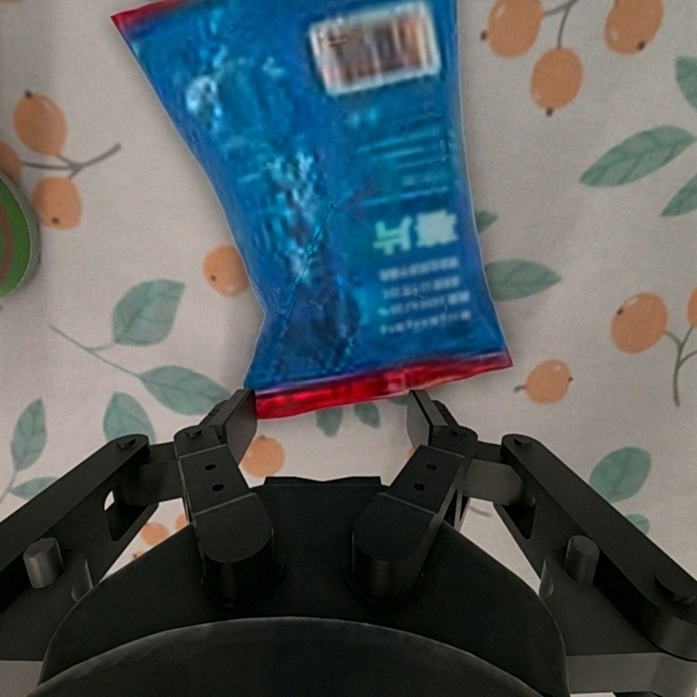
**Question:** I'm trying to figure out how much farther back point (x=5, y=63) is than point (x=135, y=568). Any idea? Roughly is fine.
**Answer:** 7 cm

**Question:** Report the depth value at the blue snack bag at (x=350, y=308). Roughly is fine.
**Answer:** 13 cm

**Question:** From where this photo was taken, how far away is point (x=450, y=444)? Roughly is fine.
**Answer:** 10 cm

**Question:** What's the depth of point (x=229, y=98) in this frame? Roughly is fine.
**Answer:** 12 cm

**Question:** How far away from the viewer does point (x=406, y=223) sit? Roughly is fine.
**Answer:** 12 cm

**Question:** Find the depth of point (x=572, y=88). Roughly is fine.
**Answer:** 13 cm

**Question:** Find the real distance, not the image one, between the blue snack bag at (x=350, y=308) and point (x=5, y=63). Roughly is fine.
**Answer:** 17 cm

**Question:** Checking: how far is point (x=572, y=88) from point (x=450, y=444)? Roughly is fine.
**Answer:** 15 cm

